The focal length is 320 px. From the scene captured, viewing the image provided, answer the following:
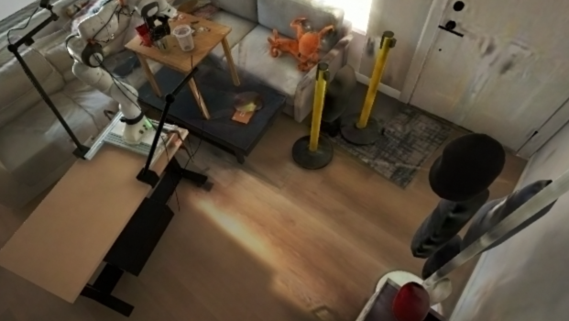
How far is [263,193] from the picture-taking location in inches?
103.10

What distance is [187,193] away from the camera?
2649 mm

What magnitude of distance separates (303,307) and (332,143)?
1.34 m

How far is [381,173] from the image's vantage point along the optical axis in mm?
2671

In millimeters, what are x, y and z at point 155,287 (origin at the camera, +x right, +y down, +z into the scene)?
(-910, 894, 2259)

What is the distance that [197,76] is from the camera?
2824 millimetres

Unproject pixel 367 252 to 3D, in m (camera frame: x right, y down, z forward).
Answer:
(0.585, 0.648, 2.335)

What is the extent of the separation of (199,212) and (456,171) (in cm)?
202.4

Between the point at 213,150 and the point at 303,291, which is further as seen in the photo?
the point at 213,150

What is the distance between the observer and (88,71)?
157.5 cm

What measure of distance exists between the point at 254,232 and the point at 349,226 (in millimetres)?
711

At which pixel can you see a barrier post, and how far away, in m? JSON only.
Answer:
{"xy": [303, 152], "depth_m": 2.751}

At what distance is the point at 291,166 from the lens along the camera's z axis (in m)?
2.75

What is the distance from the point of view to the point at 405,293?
147.0 centimetres

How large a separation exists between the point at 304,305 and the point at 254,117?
138.9 cm

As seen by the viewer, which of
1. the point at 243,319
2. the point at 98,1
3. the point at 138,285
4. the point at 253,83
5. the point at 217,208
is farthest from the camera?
the point at 98,1

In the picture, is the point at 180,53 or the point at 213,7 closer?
the point at 180,53

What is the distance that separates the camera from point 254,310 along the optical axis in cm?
215.9
